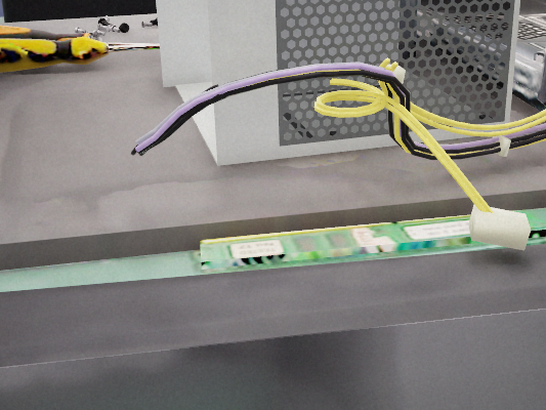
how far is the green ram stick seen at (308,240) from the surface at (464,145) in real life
Measured in 3D, the distance from the surface at (464,145) to the green ram stick seen at (308,240) is 81 millimetres.
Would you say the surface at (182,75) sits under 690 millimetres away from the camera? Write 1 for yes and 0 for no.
1
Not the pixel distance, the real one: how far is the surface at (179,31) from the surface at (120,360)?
The 3D distance between the surface at (179,31) and the surface at (120,360) comes to 274 millimetres.
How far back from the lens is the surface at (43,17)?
The depth at the surface at (43,17) is 913 millimetres.
